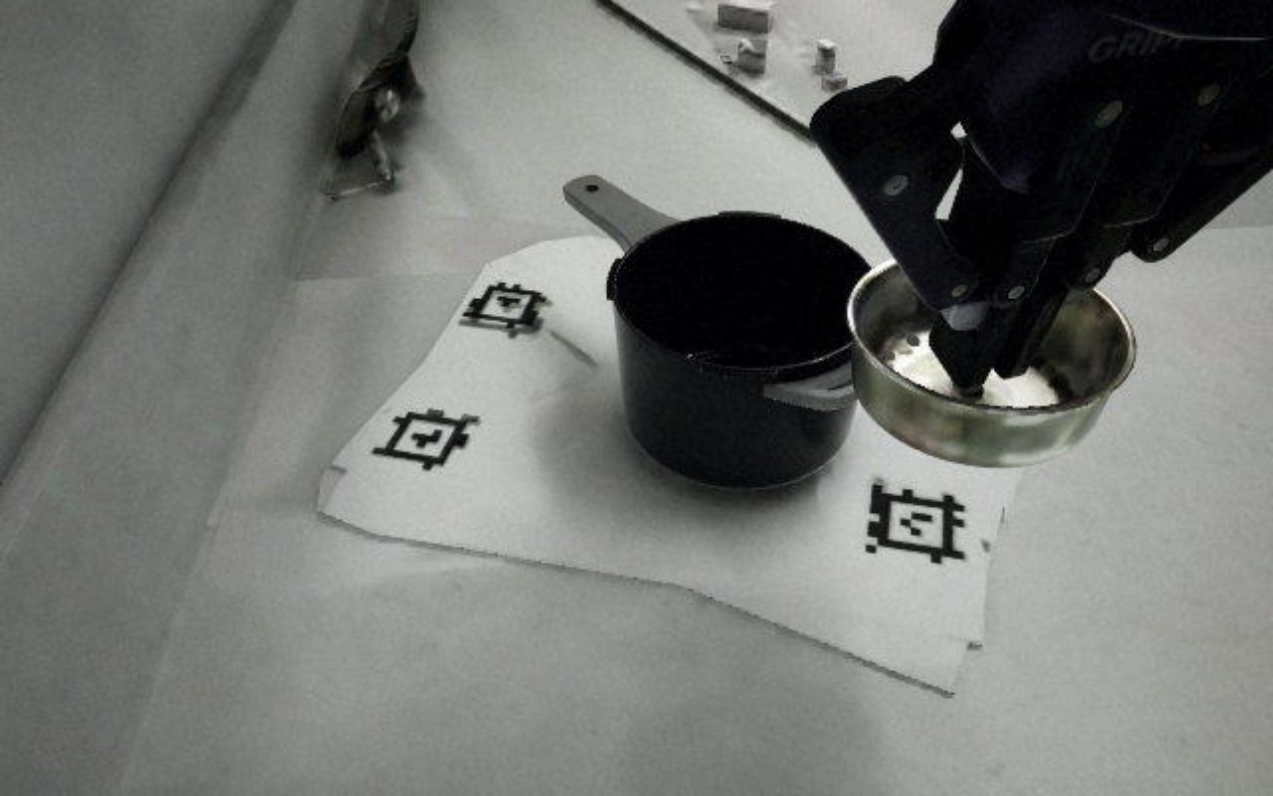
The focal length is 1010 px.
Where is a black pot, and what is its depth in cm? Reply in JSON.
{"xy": [756, 375], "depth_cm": 38.2}
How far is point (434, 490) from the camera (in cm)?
44.6
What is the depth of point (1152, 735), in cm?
35.2
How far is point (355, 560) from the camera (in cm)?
42.0
